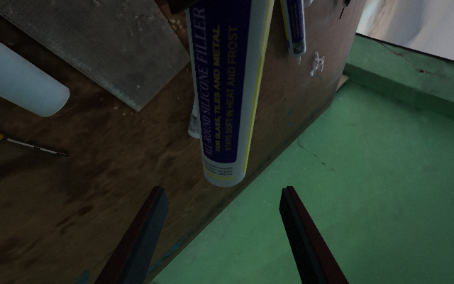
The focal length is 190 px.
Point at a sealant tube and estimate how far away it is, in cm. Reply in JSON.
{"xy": [291, 24], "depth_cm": 45.9}
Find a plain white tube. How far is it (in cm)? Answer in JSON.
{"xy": [22, 86], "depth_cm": 20.3}
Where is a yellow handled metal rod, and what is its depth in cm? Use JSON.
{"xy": [8, 138], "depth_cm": 25.1}
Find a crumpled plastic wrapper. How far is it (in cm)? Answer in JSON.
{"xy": [316, 62], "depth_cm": 67.7}
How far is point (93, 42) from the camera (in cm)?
25.7
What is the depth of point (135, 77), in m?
0.318
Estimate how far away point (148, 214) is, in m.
0.107
